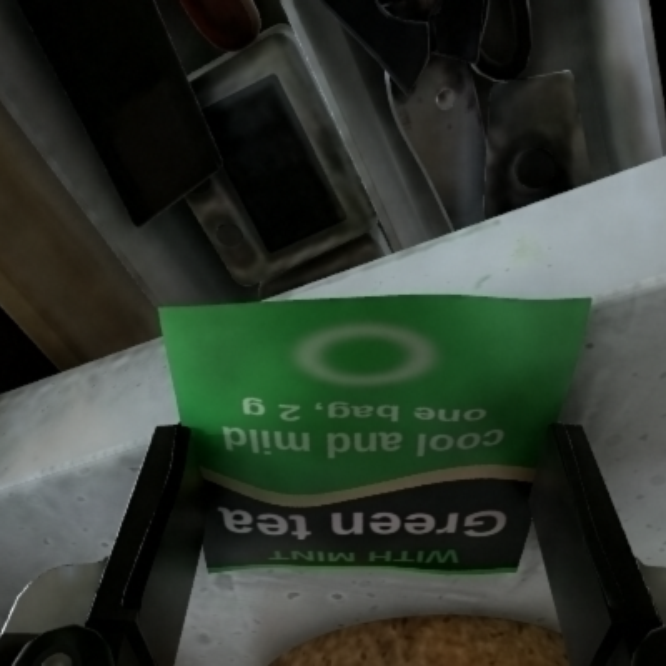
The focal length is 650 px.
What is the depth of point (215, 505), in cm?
12.5
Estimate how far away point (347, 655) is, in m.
0.16
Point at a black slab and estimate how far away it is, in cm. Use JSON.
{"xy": [154, 159], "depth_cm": 22.3}
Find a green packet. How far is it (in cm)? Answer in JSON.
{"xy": [263, 407], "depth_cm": 10.8}
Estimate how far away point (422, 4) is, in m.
0.19
